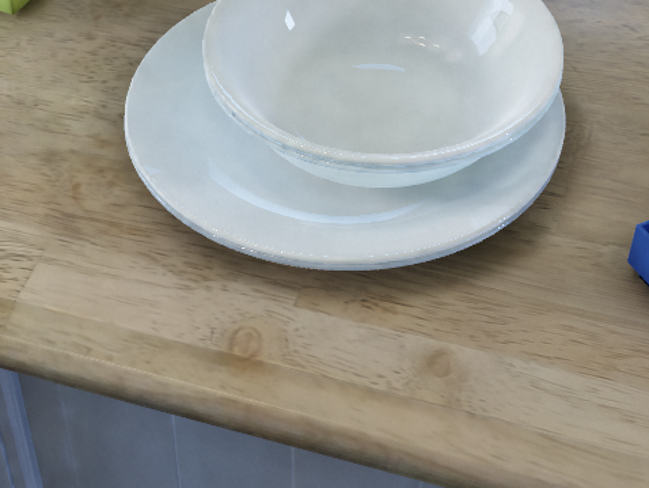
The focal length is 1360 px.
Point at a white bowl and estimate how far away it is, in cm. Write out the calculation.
Pixel: (465, 34)
Opposite edges: (202, 52), (563, 52)
Apparent span = 563 − 202 = 361 px
Actual span ≈ 13.6 cm
Distance from the camera = focal length × actual span ÷ apparent span = 1360 × 13.6 ÷ 361 = 51.2 cm
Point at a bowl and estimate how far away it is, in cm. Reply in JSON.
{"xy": [355, 174], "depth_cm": 49.9}
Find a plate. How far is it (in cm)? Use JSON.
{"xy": [340, 265], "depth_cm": 48.3}
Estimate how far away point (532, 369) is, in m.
0.465
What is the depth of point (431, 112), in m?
0.543
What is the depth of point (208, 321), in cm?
49.3
